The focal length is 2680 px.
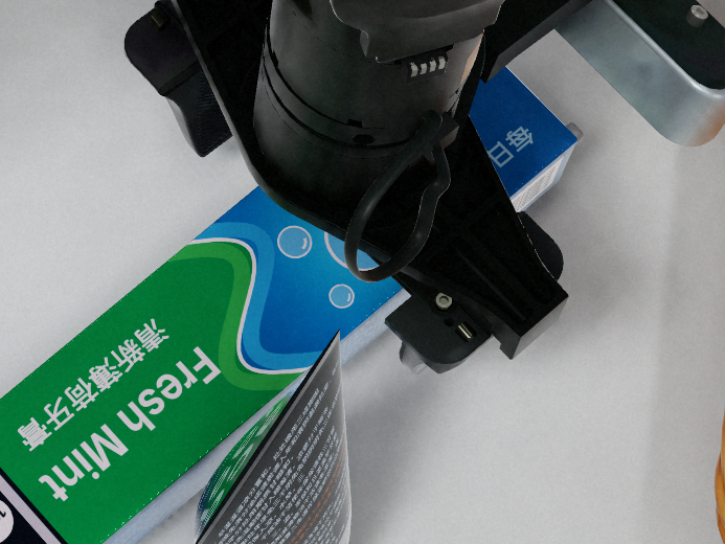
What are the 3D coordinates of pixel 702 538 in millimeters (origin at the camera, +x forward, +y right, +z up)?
(863, 109, -86)

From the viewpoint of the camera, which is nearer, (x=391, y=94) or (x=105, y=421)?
(x=391, y=94)

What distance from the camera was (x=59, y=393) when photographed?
2.719 ft

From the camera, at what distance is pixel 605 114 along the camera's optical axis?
0.912 m

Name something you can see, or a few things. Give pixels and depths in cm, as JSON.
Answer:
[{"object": "dark gray squeeze tube", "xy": [254, 502], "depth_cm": 74.7}]

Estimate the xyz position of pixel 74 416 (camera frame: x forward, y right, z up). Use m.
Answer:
(0.826, -0.089, -0.045)

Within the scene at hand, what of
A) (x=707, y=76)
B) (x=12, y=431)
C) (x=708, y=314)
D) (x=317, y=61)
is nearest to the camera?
(x=317, y=61)

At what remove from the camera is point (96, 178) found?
899 millimetres

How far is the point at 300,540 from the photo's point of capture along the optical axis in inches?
30.76

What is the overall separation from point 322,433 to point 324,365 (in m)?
0.025

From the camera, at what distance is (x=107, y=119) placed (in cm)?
90.7

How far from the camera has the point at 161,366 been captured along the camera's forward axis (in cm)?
83.3

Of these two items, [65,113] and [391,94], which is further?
[65,113]

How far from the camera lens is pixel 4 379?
2.869ft

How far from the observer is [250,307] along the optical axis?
2.756ft

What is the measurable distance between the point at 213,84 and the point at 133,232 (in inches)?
4.81

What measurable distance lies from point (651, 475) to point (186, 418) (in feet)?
0.510

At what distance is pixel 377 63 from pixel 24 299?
236 mm
